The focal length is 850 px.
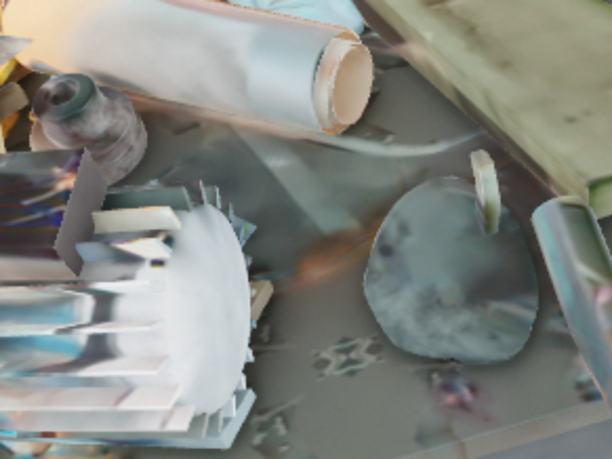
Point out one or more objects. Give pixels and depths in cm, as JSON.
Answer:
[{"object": "tan cylinder", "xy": [190, 68], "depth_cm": 62.7}, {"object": "olive green box", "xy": [518, 60], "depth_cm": 57.8}]

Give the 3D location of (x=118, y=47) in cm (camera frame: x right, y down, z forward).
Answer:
(-14.2, -13.9, 65.1)

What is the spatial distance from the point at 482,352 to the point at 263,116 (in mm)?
243

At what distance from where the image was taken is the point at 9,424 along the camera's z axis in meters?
0.480

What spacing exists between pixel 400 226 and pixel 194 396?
0.632 feet

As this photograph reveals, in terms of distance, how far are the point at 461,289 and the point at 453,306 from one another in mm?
13

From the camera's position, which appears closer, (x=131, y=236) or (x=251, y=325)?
(x=131, y=236)

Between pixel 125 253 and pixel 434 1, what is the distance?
12.62 inches

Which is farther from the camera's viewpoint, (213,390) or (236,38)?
(236,38)

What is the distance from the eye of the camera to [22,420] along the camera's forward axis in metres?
0.479

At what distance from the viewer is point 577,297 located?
1.606 ft

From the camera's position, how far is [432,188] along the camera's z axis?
1.921ft

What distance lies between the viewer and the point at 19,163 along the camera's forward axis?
456mm

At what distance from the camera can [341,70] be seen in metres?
0.659

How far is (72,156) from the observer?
0.446 m

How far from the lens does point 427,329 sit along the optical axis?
52.1cm

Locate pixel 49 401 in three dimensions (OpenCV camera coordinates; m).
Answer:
(-0.134, 0.090, 0.455)

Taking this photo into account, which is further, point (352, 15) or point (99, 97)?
point (352, 15)
